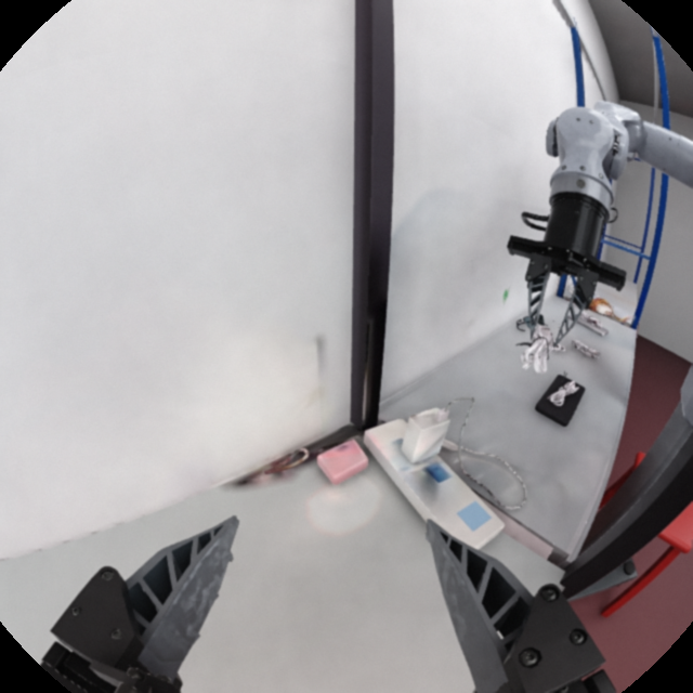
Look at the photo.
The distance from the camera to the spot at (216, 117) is 0.191 m.
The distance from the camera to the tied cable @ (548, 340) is 0.257 m.
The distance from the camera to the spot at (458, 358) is 0.626 m.
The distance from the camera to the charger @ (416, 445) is 0.340 m.
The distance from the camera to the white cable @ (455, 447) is 0.402 m.
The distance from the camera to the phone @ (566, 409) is 0.447 m.
